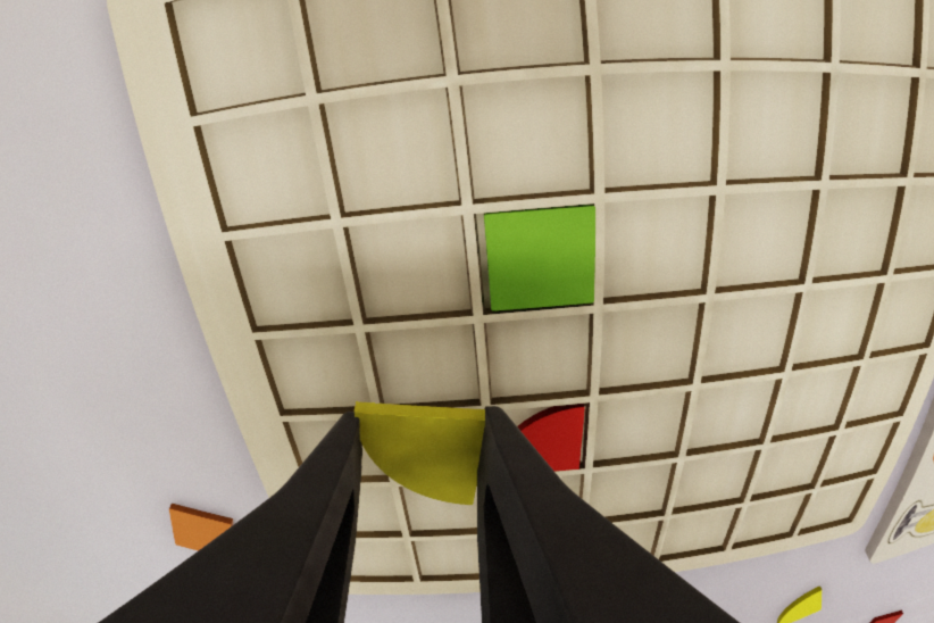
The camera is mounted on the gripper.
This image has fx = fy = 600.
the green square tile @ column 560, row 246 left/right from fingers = 30 mm right.
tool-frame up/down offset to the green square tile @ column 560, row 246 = 24 mm up.
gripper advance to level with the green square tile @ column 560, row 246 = 34 mm.
